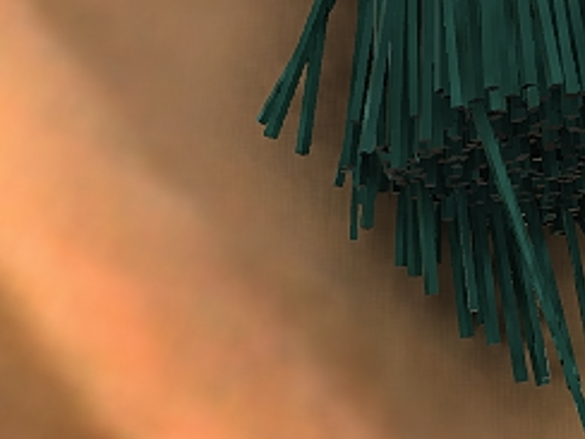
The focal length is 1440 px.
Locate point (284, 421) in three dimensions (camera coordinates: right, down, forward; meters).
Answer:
(-0.001, 0.022, 0.159)

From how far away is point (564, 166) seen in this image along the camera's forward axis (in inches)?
5.66

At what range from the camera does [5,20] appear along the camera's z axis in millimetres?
175

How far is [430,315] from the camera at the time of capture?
0.538 feet

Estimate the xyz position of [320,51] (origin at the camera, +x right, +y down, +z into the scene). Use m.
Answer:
(0.003, -0.018, 0.158)

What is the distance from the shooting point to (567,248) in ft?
0.550

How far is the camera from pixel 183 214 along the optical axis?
16.7cm

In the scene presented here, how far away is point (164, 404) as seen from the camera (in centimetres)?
16.0

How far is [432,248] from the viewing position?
5.80 inches

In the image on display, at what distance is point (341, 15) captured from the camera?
177 millimetres

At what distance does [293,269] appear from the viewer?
16.6cm
